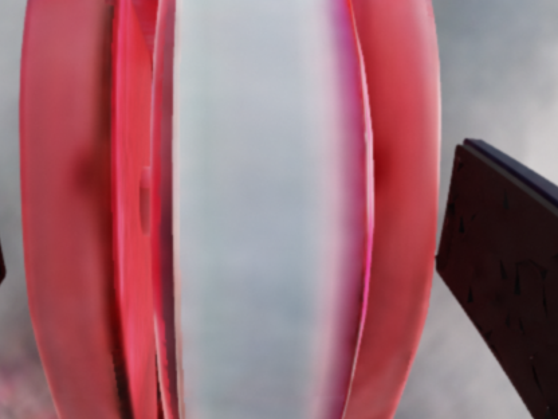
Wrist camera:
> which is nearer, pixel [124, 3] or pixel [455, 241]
pixel [124, 3]
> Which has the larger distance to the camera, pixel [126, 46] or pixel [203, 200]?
pixel [126, 46]
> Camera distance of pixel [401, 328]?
6.6 centimeters
